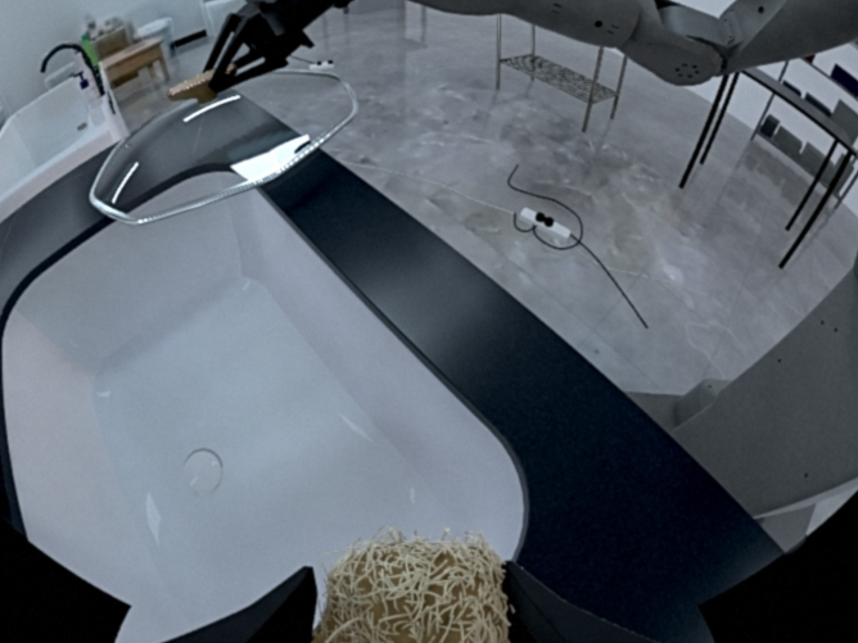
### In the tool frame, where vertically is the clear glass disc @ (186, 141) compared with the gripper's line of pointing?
8.4 inches up

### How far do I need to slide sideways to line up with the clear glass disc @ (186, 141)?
8.0 inches to the left

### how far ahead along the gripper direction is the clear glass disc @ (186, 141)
8.4 inches

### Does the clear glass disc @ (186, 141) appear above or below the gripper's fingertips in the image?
above

